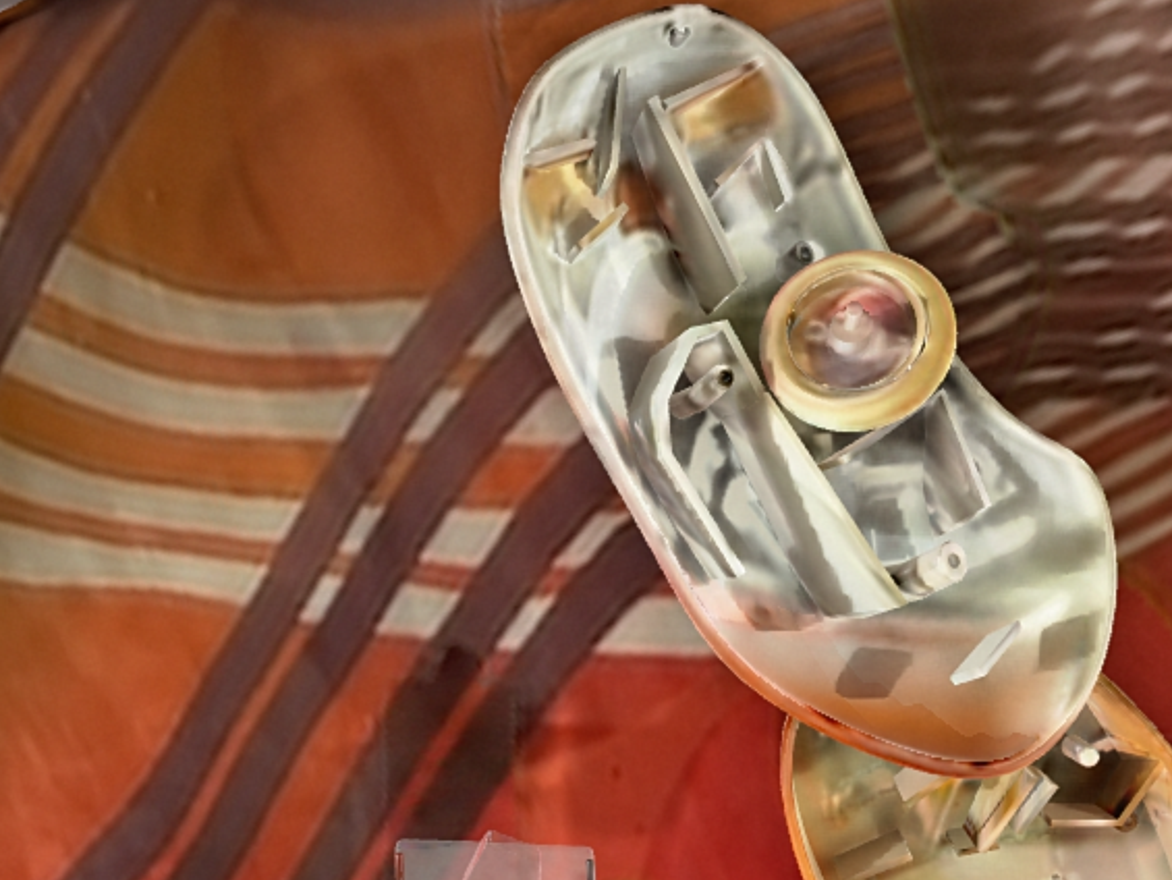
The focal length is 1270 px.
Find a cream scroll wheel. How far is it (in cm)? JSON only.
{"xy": [868, 353], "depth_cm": 16.2}
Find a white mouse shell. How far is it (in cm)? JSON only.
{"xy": [994, 551], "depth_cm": 16.8}
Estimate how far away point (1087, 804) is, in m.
0.175
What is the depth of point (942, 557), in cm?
15.0
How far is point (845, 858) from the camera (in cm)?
17.6
